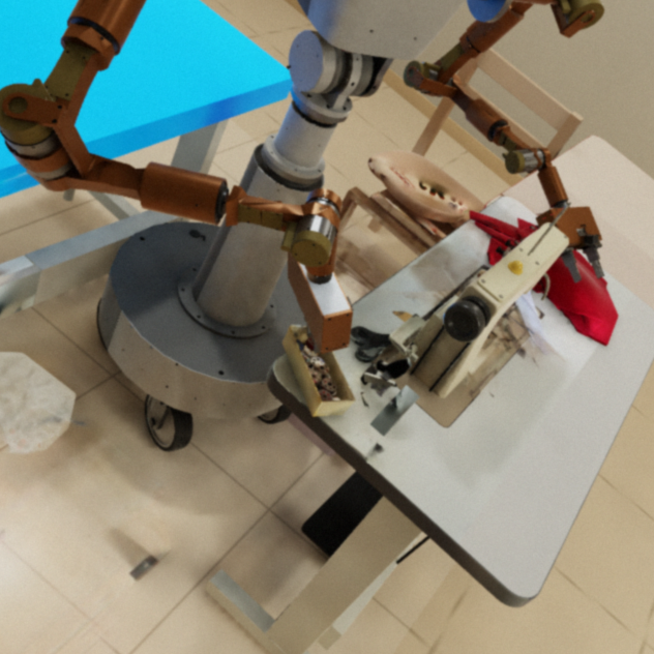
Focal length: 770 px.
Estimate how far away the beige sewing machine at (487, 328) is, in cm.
155.8
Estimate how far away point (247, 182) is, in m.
1.615
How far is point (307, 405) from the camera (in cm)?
118.3
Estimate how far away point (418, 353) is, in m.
1.330
